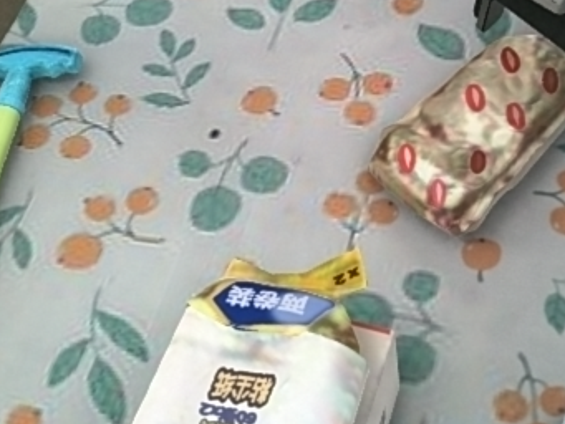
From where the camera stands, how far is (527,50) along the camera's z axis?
0.622 meters

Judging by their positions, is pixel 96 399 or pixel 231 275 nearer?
pixel 231 275

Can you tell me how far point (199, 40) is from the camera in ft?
2.333

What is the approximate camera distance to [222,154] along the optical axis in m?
0.654

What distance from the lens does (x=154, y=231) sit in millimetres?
631

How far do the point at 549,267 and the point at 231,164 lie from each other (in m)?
0.225

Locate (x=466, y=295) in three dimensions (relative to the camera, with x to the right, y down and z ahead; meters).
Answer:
(0.114, 0.052, 0.571)

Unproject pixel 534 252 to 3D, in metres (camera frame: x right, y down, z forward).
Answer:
(0.159, 0.026, 0.578)

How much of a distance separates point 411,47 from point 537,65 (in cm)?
10.3

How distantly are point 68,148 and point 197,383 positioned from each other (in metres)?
0.290

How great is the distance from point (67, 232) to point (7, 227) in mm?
42

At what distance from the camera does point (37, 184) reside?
665mm

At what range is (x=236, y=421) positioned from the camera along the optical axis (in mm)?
427

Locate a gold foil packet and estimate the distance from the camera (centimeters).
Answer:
(436, 151), 59.4 centimeters

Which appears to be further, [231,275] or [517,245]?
[517,245]

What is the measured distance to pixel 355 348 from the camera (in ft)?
1.455

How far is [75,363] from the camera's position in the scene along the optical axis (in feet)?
1.941
